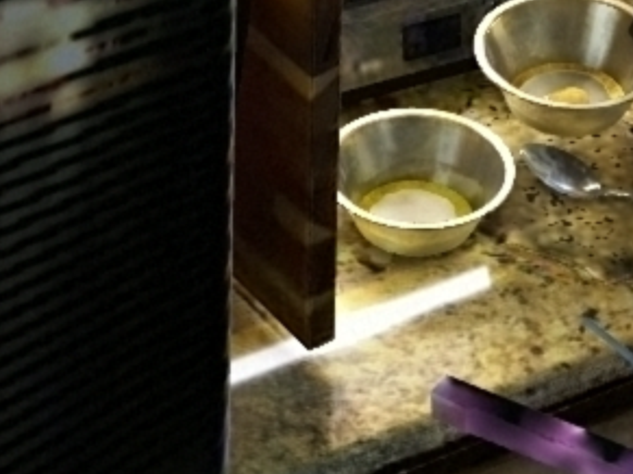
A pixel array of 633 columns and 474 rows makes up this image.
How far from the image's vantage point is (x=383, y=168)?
8.208ft

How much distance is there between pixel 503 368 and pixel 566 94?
0.232 metres

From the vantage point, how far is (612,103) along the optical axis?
2.400m

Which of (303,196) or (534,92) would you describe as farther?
(534,92)

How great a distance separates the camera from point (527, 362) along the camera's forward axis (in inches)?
93.03

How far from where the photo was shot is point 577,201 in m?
2.502

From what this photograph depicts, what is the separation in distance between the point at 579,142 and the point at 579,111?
14.7 centimetres

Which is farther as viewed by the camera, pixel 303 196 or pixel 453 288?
pixel 453 288

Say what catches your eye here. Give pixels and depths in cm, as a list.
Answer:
- silver bowl (597, 40): 250.0 cm
- silver spoon (581, 181): 251.4 cm

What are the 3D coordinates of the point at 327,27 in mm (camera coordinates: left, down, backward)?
(-7, -132, -2162)

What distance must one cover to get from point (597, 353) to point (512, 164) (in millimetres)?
164

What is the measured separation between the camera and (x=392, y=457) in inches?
90.58

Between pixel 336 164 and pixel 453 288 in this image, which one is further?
pixel 453 288

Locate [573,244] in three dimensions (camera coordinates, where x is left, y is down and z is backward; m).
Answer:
(-0.184, 0.006, -2.463)

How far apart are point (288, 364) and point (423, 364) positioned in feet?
0.305

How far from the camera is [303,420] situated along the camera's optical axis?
2.311 m

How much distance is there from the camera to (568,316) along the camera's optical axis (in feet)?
7.879

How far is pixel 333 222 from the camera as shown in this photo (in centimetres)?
227.5
